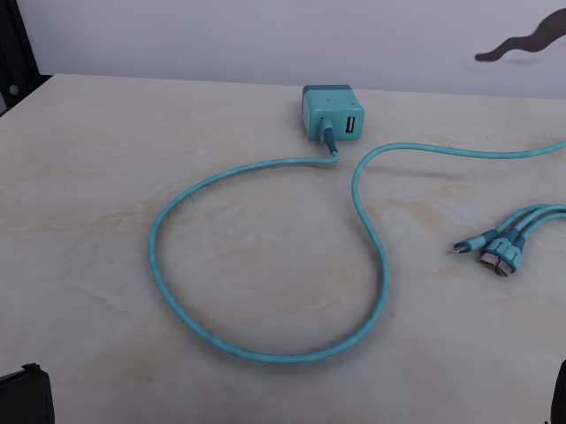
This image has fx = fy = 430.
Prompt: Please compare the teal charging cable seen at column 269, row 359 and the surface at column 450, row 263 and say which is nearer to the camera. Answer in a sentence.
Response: Between the teal charging cable seen at column 269, row 359 and the surface at column 450, row 263, the lens is nearest to the teal charging cable seen at column 269, row 359.

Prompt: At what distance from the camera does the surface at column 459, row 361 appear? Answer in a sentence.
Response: The photo places the surface at column 459, row 361 at a depth of 179 mm.

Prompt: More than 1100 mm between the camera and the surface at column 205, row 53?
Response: no

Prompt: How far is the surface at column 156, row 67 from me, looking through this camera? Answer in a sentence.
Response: From the lens, the surface at column 156, row 67 is about 450 mm away.

